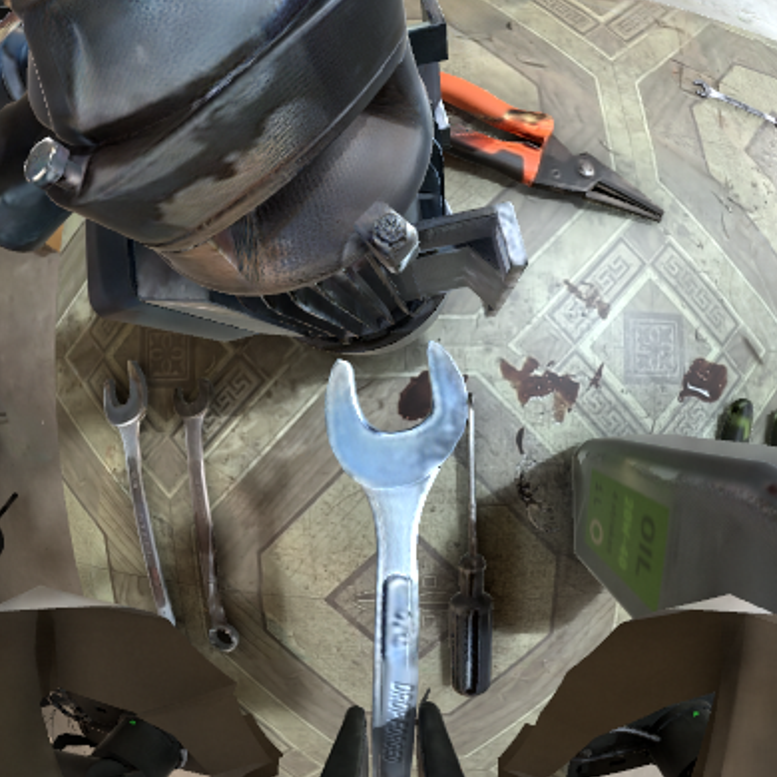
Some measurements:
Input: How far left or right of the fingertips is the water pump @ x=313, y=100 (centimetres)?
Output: 1.4 cm to the left
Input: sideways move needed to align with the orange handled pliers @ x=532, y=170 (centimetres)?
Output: 9.0 cm to the right
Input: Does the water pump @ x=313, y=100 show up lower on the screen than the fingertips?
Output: no
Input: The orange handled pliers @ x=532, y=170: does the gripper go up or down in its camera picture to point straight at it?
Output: up
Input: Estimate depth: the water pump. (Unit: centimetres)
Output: ~7.4 cm
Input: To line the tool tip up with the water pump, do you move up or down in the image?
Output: up
